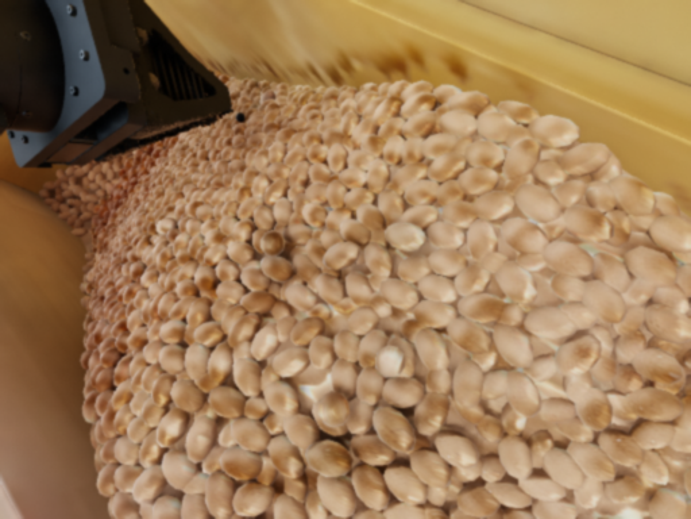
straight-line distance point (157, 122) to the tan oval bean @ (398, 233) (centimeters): 12
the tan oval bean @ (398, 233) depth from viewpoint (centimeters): 14
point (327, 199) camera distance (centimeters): 17
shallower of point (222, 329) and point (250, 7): point (222, 329)
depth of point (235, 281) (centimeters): 17
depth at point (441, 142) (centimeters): 15
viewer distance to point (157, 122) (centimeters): 16
